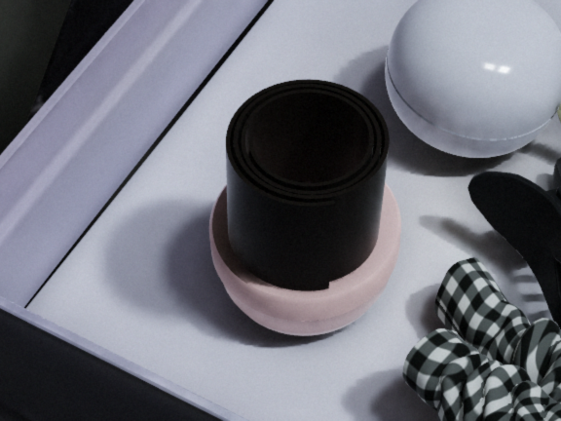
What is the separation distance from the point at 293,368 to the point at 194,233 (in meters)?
0.054

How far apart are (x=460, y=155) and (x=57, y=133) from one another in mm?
115

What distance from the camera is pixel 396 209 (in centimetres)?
39.9

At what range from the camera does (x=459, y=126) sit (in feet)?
1.363

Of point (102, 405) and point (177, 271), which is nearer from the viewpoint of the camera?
point (102, 405)

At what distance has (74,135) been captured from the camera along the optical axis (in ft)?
1.323

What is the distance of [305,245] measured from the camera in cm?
36.7

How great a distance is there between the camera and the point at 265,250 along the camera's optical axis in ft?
1.229

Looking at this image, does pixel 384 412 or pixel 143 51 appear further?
pixel 143 51

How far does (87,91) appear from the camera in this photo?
399mm

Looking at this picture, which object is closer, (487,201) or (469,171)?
(487,201)

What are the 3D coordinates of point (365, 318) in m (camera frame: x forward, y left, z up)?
(0.410, -0.023, -0.029)

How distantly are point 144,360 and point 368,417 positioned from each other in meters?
0.063

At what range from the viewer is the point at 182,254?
16.73 inches

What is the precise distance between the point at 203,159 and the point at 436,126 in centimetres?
7.2

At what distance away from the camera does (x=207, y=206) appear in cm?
43.5

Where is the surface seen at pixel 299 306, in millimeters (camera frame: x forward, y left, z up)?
(384, -5, -25)
